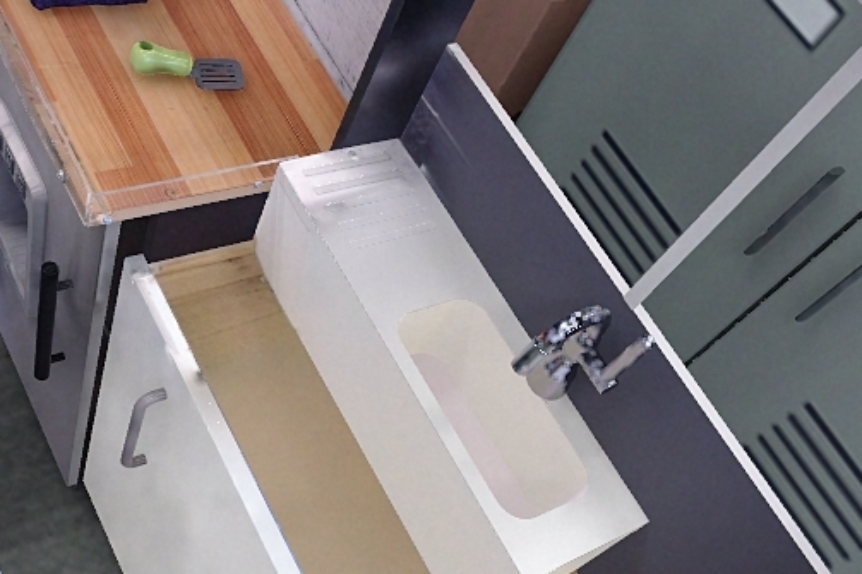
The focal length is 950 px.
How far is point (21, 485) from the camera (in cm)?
108.4
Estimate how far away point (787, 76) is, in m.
1.034
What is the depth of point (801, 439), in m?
1.149
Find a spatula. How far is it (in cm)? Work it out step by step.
Location: (149, 62)
Endpoints: (130, 56), (243, 79)
Span in the image = sqrt((243 - 130)^2 + (79 - 56)^2) = 115 px
Actual span ≈ 9.0 cm
Depth = focal length * actual span / span in the image = 950 * 9.0 / 115 = 74.3 cm
